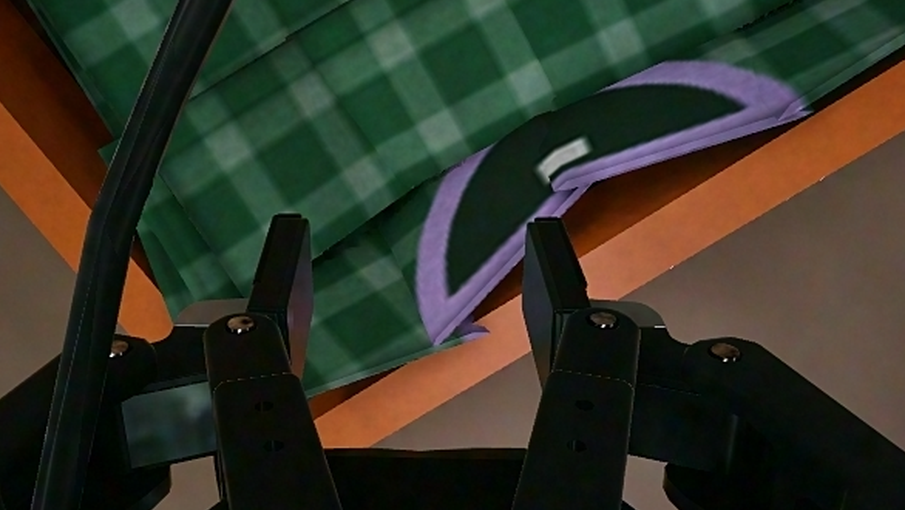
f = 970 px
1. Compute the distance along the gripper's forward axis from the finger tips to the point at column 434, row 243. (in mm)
167 mm.
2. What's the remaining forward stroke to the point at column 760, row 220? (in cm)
Roughly 19.8 cm.
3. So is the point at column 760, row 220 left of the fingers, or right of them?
I'm going with right.
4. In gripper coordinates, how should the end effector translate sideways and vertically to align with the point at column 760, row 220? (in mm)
The gripper should go 148 mm right and 78 mm down.
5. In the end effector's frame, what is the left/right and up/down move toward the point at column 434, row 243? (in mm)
You'd move 8 mm right and 74 mm down.
